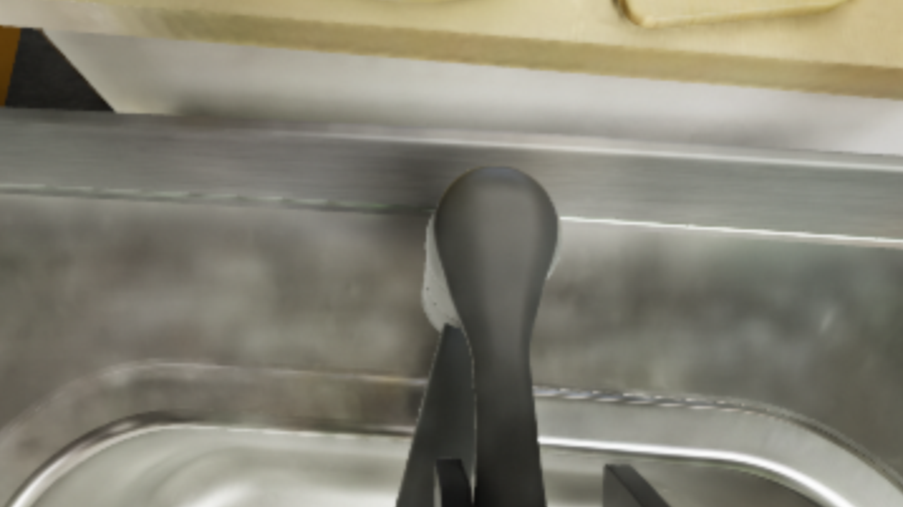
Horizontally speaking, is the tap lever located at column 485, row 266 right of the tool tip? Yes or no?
No.
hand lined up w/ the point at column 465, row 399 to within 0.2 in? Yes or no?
No.
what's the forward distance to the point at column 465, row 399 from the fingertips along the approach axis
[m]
0.061 m.
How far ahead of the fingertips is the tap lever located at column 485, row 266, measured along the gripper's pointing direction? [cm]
1.5 cm.
